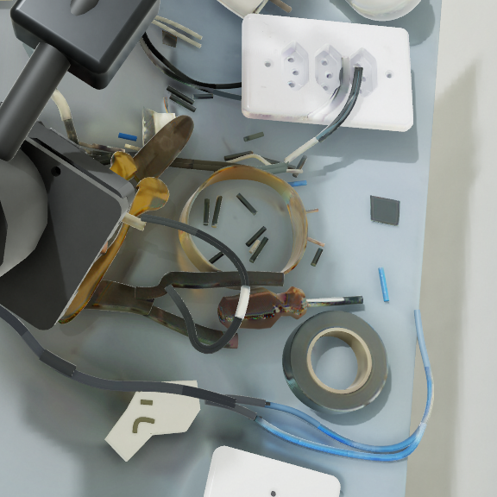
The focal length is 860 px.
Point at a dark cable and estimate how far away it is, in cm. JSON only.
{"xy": [32, 342], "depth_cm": 53.7}
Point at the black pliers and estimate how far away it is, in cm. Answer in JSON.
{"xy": [122, 295], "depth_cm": 54.5}
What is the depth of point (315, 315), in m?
0.548
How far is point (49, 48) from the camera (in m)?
0.307
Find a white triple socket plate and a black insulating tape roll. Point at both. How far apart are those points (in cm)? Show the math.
White triple socket plate: pixel (278, 81), depth: about 56.9 cm
Black insulating tape roll: pixel (367, 390), depth: about 53.8 cm
Gap in the image plane: about 20.6 cm
Depth gap = 56.9 - 53.8 = 3.1 cm
Distance = sqrt(gap in the image plane^2 + depth gap^2) = sqrt(20.6^2 + 3.1^2) = 20.8 cm
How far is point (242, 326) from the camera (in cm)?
54.4
